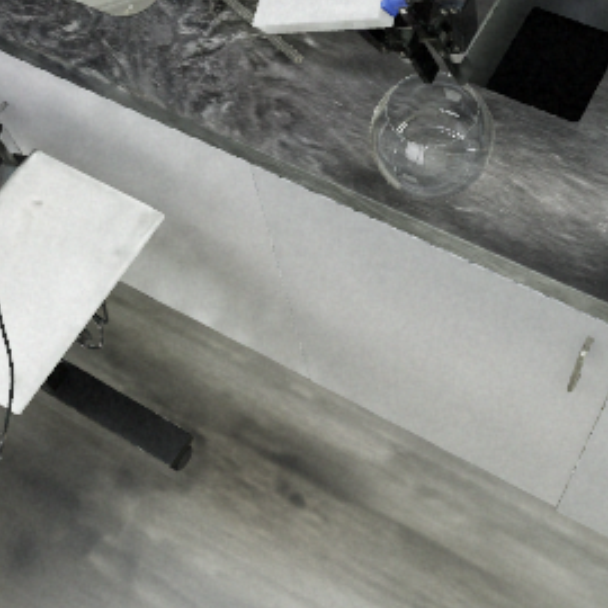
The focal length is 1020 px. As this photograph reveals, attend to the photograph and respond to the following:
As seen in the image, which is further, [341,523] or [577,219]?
[341,523]

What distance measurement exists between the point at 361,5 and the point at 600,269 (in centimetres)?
39.3

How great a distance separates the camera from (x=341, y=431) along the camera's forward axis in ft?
6.08

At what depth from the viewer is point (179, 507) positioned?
182.6 cm

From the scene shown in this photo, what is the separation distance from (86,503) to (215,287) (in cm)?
50.4

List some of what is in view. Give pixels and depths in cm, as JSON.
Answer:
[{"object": "clear glass container", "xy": [428, 142], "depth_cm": 106.6}]

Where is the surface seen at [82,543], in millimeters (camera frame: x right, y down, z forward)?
(-385, 414, 1819)

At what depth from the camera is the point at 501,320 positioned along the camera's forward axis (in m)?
1.15

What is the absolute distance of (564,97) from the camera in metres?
1.61

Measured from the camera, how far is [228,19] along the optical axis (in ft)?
3.84

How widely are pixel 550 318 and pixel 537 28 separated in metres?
0.62

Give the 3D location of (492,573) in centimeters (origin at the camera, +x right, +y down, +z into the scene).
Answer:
(31.0, 44.1, 172.6)

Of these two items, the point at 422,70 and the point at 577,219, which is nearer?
the point at 422,70

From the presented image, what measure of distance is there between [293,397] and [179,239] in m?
0.49

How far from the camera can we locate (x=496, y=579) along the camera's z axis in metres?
1.72

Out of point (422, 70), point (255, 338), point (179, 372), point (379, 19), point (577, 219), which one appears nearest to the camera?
point (379, 19)

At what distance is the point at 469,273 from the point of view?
1.09 m

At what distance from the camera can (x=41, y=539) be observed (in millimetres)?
1829
